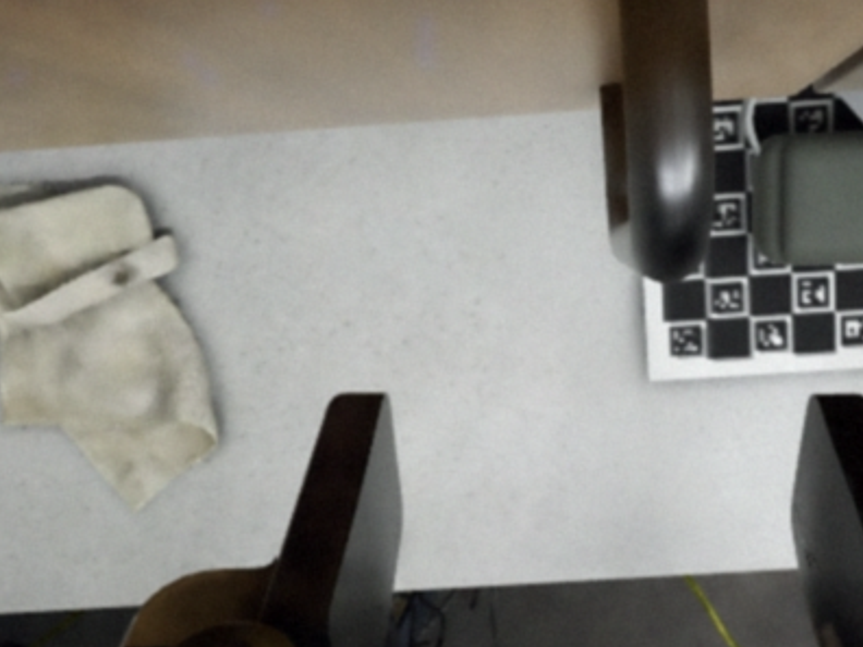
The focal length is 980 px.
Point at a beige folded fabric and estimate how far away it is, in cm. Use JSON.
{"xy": [110, 384], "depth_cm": 71.4}
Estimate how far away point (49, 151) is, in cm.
71.6
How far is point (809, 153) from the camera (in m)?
0.610
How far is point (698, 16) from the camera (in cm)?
8.5
